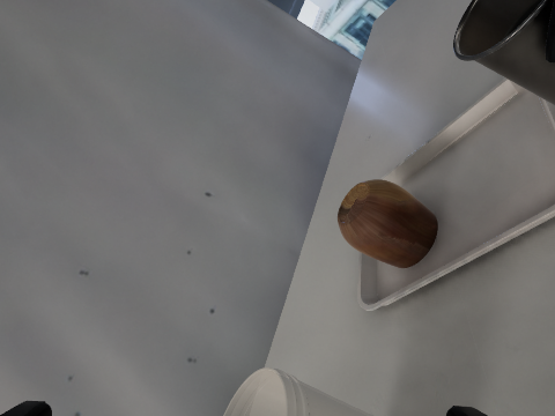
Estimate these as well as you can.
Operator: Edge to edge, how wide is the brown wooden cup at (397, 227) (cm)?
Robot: 9.5 centimeters
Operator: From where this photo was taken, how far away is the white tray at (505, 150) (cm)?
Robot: 42.2 centimeters
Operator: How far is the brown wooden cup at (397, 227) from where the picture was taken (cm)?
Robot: 42.8 centimeters
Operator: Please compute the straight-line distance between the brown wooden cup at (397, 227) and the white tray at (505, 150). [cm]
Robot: 11.9 centimeters
